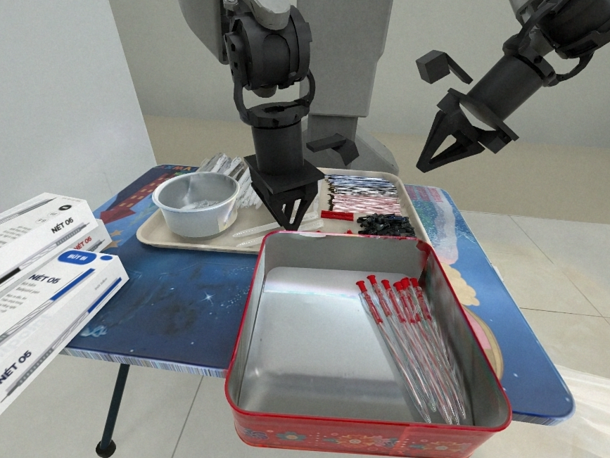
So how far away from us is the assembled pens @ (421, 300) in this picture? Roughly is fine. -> Around 31 cm.
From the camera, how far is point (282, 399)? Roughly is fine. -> Around 23 cm.
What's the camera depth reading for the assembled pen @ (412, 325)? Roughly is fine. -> Around 28 cm.
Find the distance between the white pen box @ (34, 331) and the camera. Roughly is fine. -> Around 23 cm.
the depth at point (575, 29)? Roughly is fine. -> Around 29 cm.
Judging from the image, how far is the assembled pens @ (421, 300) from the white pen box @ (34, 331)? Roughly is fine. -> Around 37 cm.
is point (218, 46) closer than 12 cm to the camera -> No.
